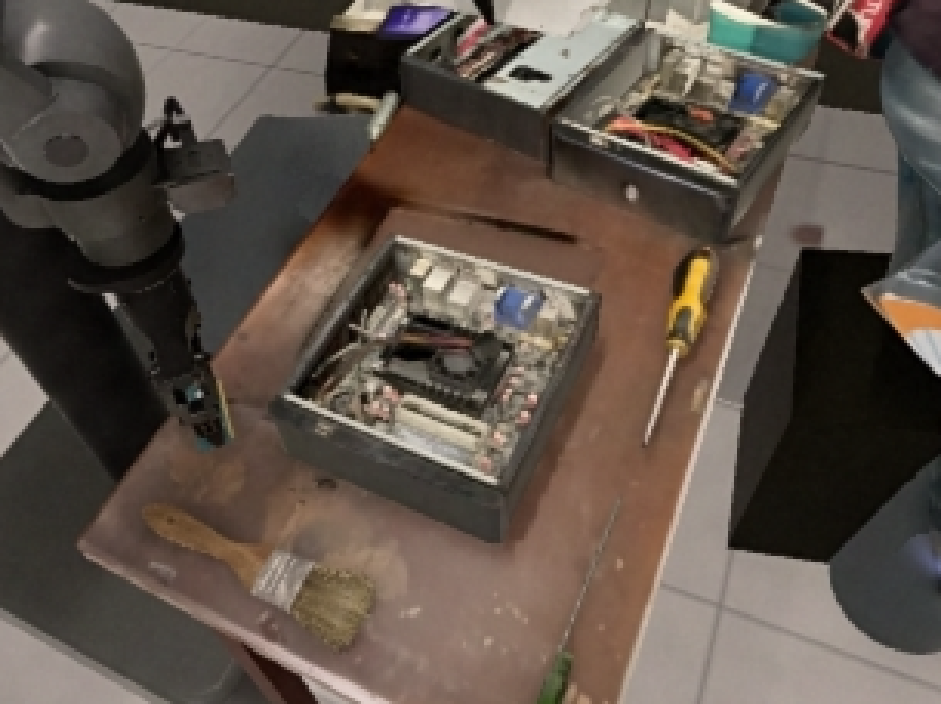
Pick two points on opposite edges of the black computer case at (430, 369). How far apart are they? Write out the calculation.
Physical span ≈ 20.7 cm
Edges: (327, 323), (555, 424)
Span in the image = √((555 - 327)² + (424 - 323)²) = 249 px
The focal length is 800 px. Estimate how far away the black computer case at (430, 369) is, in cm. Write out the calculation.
Depth = focal length × physical span / span in the image = 800 × 20.7 / 249 = 66.5 cm
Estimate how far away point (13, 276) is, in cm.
86.8
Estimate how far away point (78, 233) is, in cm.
46.9
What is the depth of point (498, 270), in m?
0.678
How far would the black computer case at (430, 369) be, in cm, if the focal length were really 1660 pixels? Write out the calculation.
Depth = focal length × physical span / span in the image = 1660 × 20.7 / 249 = 138.0 cm
